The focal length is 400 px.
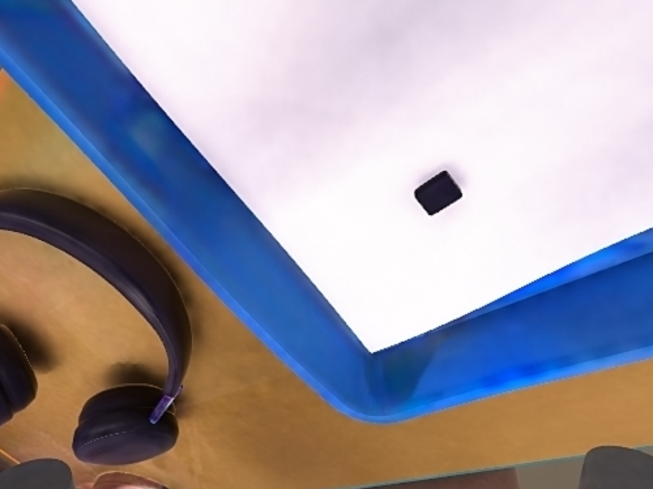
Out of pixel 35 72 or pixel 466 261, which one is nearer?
pixel 35 72

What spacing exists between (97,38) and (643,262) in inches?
9.02

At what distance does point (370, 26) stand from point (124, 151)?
9.8 cm

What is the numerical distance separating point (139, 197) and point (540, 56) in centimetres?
14.6

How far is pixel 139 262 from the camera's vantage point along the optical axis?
192 millimetres

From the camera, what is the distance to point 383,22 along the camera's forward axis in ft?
0.449

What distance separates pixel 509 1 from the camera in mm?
130

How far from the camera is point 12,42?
0.126 metres

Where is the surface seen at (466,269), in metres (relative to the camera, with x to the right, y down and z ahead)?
(0.058, 0.012, 0.182)

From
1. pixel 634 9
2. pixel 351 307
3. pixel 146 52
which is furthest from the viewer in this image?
pixel 351 307

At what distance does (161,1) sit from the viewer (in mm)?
142

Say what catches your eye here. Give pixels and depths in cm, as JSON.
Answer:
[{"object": "small black block", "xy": [436, 194], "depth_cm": 15.7}]

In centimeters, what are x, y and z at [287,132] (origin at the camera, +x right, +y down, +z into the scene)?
(-1.8, -4.4, 16.1)

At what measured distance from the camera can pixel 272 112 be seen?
0.516 ft

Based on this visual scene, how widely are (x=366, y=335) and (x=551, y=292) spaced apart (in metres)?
0.087

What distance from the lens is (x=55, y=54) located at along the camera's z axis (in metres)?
0.136

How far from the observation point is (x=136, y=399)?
24.2cm

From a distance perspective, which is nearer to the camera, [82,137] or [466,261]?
[82,137]
